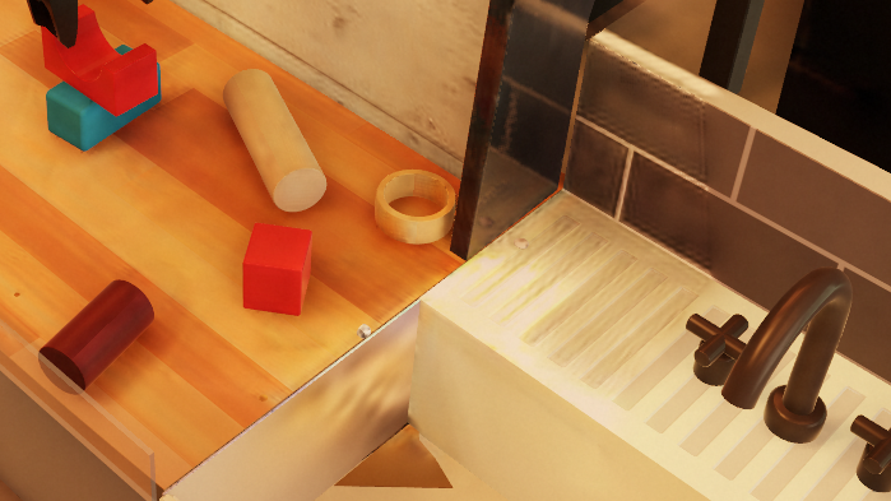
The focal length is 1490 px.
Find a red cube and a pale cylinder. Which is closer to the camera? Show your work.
Red cube: pixel (281, 249), depth ≈ 70.1 cm
Pale cylinder: pixel (263, 125), depth ≈ 77.8 cm
Compare the depths: 70.1 < 77.8
Closer to the camera: red cube
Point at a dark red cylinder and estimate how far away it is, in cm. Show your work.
Position in the image: (101, 348)
Opposite edges: (79, 311), (122, 353)
Size in pixels = √((122 − 79)² + (353 − 311)²) = 60 px
Physical size ≈ 2.7 cm
Depth = focal length × physical size / size in pixels = 1490 × 2.7 / 60 = 67.1 cm
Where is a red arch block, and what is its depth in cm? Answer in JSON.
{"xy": [116, 72], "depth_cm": 76.1}
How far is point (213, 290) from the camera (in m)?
0.722
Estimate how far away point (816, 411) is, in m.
0.658
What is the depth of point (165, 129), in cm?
81.7
